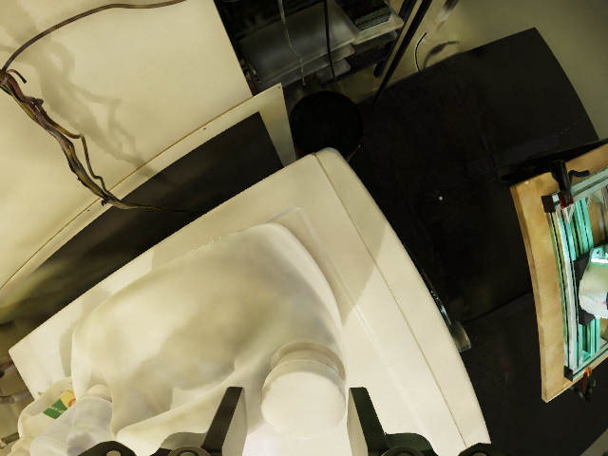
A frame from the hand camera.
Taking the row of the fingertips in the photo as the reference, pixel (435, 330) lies above it.
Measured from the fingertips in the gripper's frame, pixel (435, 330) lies 7 inches right, 3 inches down and 10 inches forward.
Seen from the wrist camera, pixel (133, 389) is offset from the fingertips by 4 inches left.
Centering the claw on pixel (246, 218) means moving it 3 inches left and 3 inches up.
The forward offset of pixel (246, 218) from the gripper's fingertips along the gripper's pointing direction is 10 inches.
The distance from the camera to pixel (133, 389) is 6 inches.
